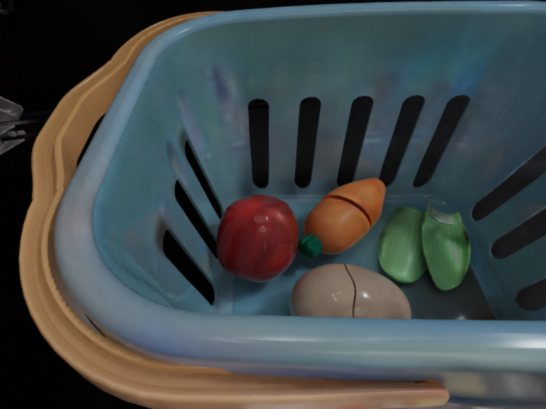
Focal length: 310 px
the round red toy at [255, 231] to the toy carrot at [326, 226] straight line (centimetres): 5.0
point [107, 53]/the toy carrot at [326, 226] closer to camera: toy carrot at [326, 226]
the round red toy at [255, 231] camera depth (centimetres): 17.2
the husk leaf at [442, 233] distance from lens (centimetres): 23.5
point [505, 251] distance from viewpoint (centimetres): 23.4
